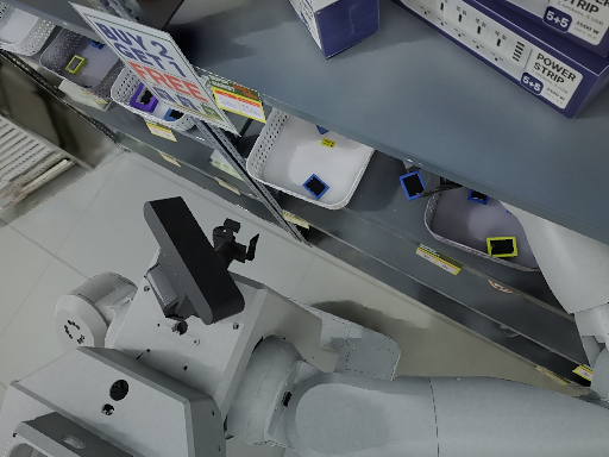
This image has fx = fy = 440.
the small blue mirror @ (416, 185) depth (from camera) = 0.88 m
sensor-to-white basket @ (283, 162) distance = 1.08 m
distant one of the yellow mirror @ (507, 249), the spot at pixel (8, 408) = the yellow mirror @ (507, 249)
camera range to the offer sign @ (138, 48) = 0.76 m
